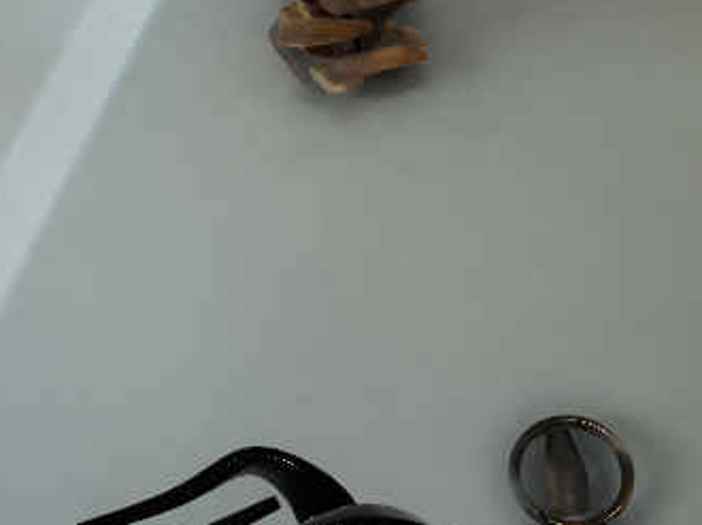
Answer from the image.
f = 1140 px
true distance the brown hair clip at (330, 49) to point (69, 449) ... 128 millimeters
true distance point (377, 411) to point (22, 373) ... 87 millimeters
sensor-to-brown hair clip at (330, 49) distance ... 312 millimeters
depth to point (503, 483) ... 260 millimeters
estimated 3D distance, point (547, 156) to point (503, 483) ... 94 millimeters
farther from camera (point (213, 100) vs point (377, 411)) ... point (213, 100)
